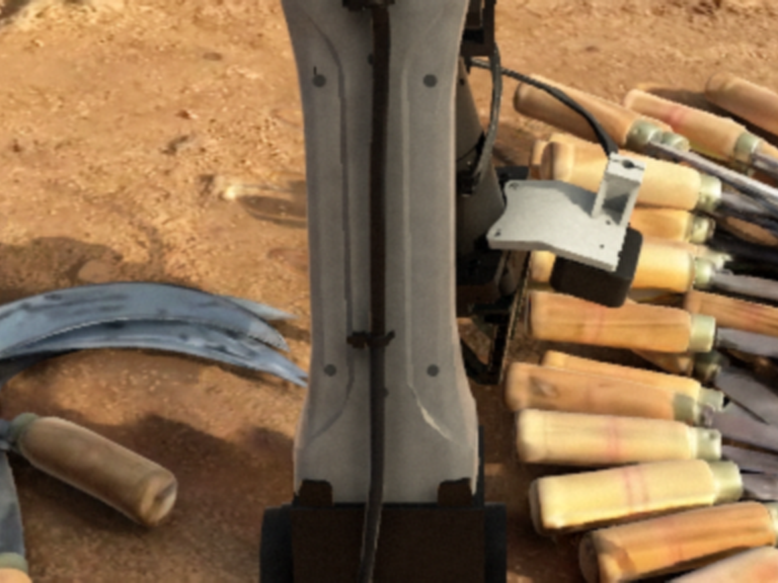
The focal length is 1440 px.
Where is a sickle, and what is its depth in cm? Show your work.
Location: (637, 324)
Edge pixels: (524, 314), (714, 333)
Span in pixels = √((714 − 524)² + (333 − 314)²) = 191 px
Real span ≈ 11.3 cm
Distance from the camera = focal length × real span ÷ span in pixels = 1440 × 11.3 ÷ 191 = 85.2 cm
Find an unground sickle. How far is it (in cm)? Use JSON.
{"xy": [566, 389], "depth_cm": 83.0}
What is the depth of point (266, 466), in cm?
81.9
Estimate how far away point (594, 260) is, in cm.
73.2
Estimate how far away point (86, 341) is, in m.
0.901
